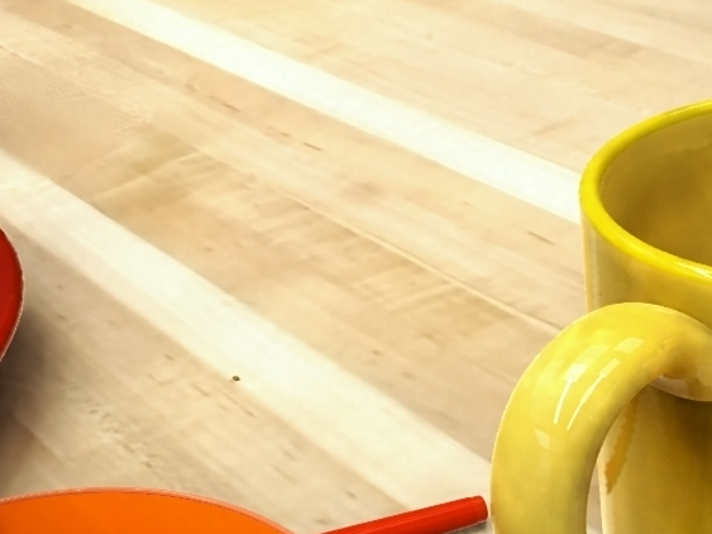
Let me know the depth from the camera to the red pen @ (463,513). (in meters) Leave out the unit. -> 0.368
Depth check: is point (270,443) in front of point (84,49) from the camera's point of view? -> yes
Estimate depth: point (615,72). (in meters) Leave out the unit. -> 0.626
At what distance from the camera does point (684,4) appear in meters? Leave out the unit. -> 0.691
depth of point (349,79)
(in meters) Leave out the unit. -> 0.651
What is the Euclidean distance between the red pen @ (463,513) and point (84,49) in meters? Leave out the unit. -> 0.412
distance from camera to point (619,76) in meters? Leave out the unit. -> 0.621
